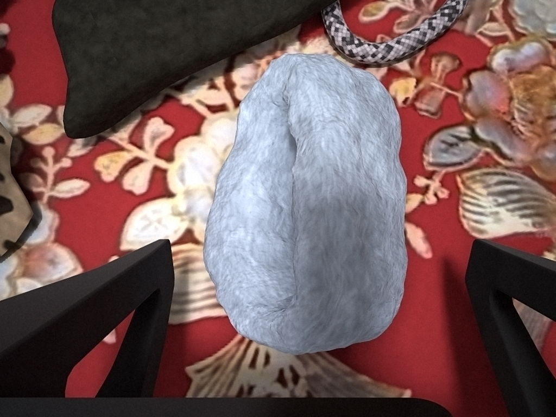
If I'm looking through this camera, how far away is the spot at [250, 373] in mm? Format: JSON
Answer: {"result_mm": 150}
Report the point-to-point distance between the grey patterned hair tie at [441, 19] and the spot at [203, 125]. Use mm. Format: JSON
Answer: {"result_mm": 93}
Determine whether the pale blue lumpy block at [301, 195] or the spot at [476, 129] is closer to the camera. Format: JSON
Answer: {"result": "pale blue lumpy block at [301, 195]"}
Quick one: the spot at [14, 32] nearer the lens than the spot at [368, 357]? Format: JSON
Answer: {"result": false}
